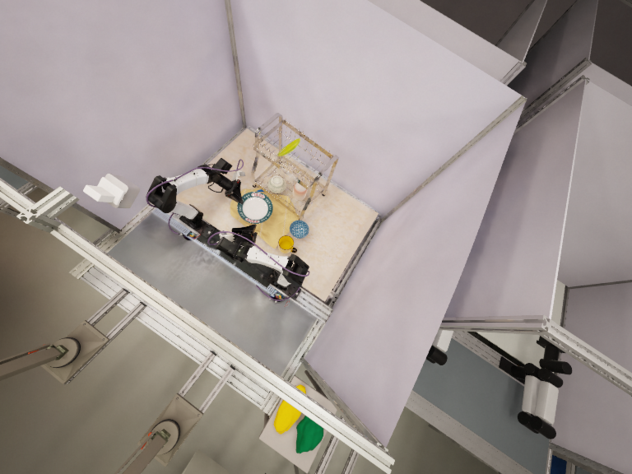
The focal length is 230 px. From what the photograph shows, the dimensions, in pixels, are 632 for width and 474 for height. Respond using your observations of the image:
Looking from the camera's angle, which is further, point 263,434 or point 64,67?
point 263,434

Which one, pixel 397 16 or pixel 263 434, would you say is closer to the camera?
pixel 397 16

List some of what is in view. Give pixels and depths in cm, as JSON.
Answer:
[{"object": "silver dish rack", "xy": [334, 159], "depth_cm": 115.9}, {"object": "white plate", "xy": [251, 211], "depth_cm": 129.5}]

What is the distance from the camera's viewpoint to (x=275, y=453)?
1773 mm

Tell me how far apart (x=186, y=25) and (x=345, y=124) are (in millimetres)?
801

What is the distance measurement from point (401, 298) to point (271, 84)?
4.273 feet

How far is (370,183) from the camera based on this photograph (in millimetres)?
1457

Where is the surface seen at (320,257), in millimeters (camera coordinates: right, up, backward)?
(28, -129, -1407)

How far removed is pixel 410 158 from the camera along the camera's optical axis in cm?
116.5

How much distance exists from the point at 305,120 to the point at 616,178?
60.72 inches

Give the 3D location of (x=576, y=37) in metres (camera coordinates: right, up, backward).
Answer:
(1.326, 1.016, -1.165)

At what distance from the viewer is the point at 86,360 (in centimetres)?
99.5

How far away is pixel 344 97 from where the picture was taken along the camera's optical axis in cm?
110.8

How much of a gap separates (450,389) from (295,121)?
179.6 cm

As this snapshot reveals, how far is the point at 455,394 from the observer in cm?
128.0

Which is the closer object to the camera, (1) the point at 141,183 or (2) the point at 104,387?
(1) the point at 141,183

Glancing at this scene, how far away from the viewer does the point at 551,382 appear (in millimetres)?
1186

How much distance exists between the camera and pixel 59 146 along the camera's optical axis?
817mm
